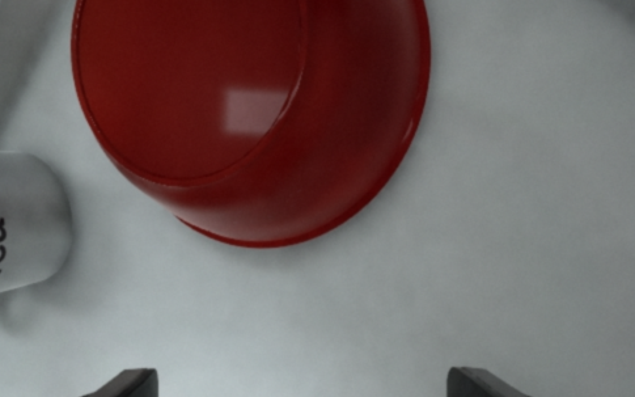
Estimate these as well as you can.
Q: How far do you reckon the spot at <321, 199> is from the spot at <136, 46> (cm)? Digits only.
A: 8.8
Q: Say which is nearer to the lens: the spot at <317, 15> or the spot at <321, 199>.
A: spot at <317, 15>
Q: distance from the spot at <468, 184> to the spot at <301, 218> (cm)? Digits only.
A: 6.9
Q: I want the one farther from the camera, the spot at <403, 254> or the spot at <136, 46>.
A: spot at <403, 254>
